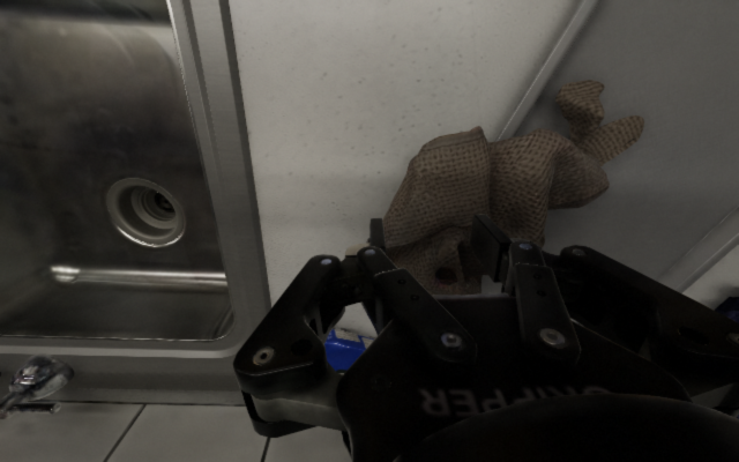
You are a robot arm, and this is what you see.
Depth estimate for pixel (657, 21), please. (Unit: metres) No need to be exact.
around 0.23 m

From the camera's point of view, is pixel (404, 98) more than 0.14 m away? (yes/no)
yes

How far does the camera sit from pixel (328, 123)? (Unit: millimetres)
around 264 mm

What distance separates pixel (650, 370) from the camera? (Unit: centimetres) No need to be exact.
around 7 cm

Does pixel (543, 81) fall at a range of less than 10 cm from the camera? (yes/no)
no

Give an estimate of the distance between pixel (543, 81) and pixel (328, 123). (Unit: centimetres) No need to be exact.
around 19 cm

